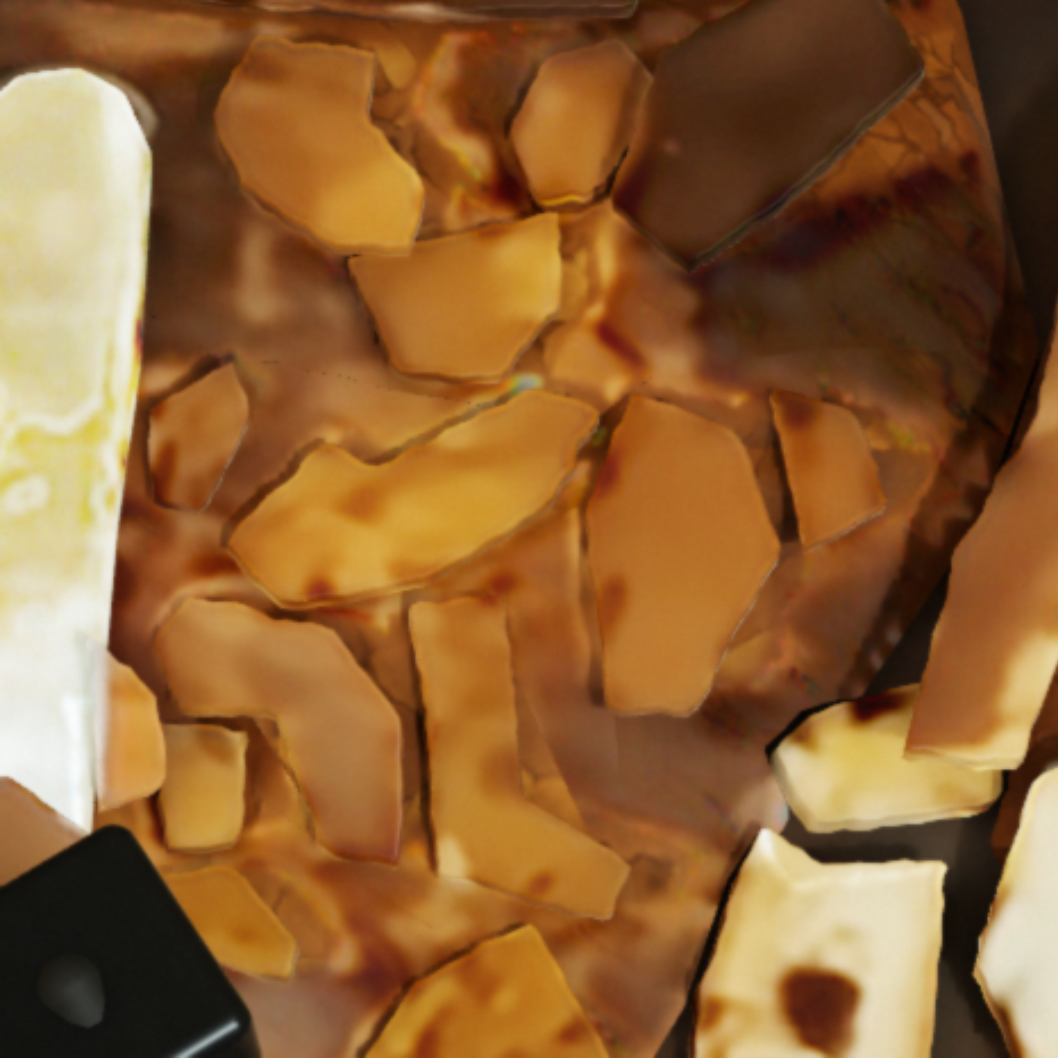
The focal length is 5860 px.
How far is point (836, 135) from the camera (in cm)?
116.1
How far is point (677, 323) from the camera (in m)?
1.17
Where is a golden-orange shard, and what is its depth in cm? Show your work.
Pixel: (393, 518)
Edge pixels: (229, 554), (576, 460)
Size in pixels = √((576 - 229)² + (554 - 460)²) = 360 px
Real size ≈ 7.1 cm
Distance from the camera = focal length · real size / size in pixels = 5860 · 7.1 / 360 = 115.6 cm
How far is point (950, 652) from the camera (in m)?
1.15
